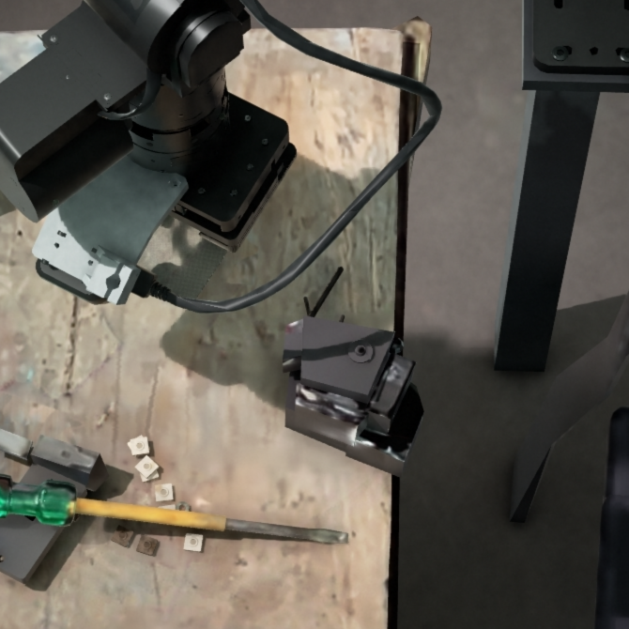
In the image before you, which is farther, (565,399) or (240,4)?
(565,399)

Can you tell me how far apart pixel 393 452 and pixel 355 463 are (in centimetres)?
3.5

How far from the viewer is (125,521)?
4.501 feet

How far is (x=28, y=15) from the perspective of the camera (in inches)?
89.14

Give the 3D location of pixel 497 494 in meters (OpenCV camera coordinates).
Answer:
(0.150, 0.147, 2.088)

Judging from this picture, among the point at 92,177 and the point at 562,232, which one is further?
the point at 562,232

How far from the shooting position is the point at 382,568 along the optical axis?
4.461 feet

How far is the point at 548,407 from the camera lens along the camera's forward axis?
193.8 centimetres

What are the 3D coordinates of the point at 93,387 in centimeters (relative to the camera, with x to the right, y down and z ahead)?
(-12.2, 4.0, 140.1)

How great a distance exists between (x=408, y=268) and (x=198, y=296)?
0.759 meters

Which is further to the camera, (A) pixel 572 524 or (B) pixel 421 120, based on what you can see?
(B) pixel 421 120

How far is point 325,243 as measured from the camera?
1263 mm

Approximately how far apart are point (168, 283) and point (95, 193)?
0.112 m

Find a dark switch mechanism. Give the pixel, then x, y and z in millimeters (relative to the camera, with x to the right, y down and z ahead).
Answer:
(336, 397), at (12, 44, 1340)

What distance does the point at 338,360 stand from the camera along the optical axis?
52.61 inches

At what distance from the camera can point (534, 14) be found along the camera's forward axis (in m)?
1.474

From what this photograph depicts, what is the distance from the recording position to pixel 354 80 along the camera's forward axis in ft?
4.826

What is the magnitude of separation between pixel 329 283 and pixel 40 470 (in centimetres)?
18.6
